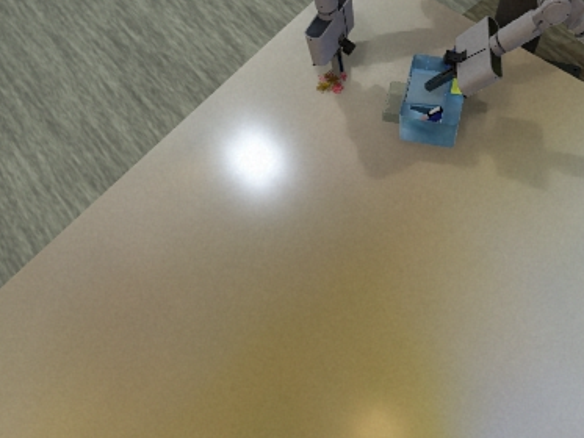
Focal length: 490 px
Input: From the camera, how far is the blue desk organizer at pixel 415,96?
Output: about 1205 mm
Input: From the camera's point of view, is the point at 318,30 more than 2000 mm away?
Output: no
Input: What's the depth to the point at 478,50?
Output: about 1062 mm
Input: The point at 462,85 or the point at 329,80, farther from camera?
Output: the point at 329,80
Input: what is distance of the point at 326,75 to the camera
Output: about 1388 mm
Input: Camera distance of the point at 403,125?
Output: about 1211 mm
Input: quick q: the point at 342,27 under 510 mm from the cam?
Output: no
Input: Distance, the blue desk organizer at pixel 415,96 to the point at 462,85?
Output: about 150 mm
